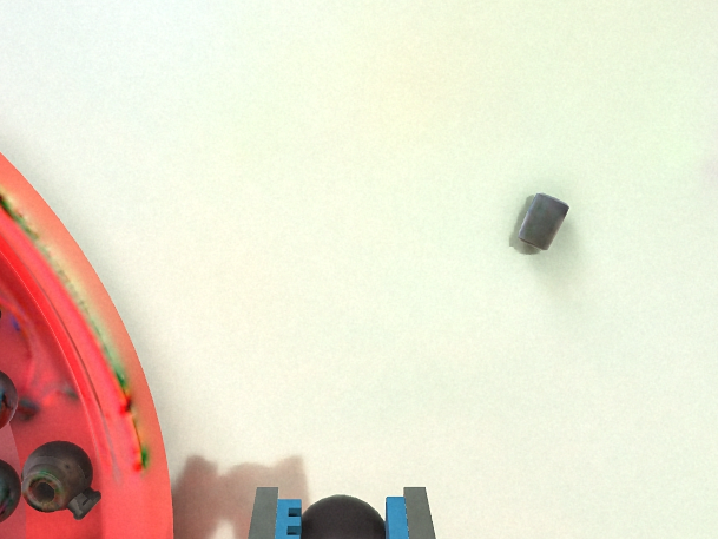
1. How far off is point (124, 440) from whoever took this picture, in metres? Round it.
Estimated at 0.19 metres.
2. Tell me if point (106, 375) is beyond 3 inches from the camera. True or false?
True
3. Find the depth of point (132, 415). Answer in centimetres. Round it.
The camera is 19 centimetres from point (132, 415).
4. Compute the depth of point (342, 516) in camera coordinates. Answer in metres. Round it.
0.14 metres or so.
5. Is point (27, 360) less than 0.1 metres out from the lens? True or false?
False
